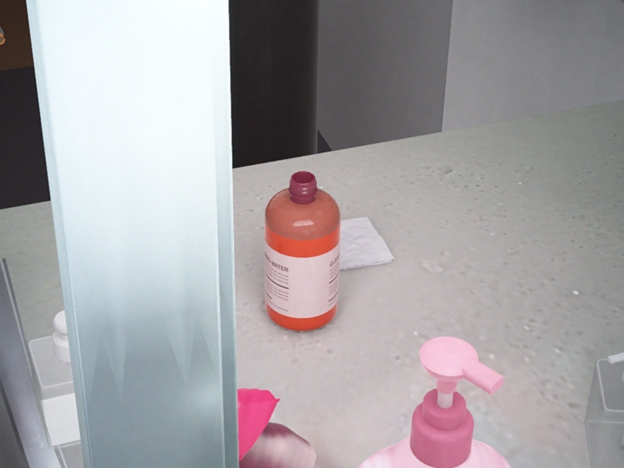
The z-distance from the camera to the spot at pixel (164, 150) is 43 cm.
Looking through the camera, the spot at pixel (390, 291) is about 127 cm away.
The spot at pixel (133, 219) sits 45 cm from the camera.
